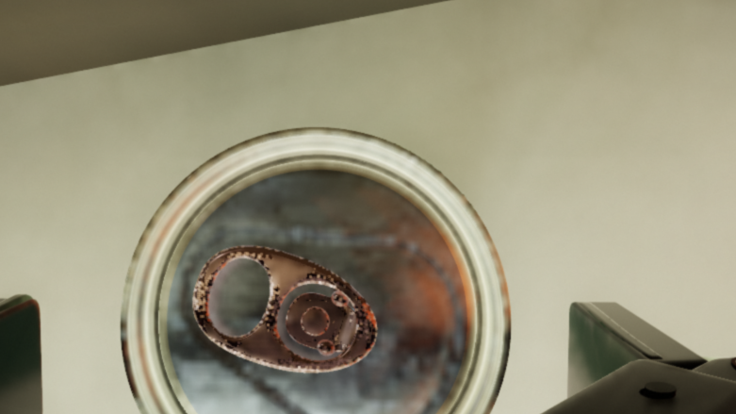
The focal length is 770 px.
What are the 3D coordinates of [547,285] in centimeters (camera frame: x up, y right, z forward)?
(-2.1, 4.8, 20.9)

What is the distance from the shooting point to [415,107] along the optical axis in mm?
211

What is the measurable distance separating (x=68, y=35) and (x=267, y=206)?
0.10 m

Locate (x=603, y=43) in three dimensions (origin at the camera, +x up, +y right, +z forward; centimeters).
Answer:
(4.5, 6.5, 21.1)

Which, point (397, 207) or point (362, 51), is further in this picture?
point (362, 51)

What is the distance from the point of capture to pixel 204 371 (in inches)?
4.25

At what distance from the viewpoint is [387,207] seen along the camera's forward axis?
10.9 cm

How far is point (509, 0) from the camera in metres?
0.21

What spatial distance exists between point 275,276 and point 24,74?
0.446 feet

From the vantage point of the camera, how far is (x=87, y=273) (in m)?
0.21

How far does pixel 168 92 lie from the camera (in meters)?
0.21

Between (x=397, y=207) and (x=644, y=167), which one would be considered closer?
(x=397, y=207)

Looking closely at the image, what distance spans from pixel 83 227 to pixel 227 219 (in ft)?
0.39

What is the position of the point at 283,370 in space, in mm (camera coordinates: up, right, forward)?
(-22, -12, 107)

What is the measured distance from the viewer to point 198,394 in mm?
108

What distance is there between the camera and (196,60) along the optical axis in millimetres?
212

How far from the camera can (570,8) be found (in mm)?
211

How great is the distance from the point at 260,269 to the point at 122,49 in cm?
11.6

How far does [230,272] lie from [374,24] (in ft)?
0.40

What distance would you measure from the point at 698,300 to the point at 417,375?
13.0 centimetres

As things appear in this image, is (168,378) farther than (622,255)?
No
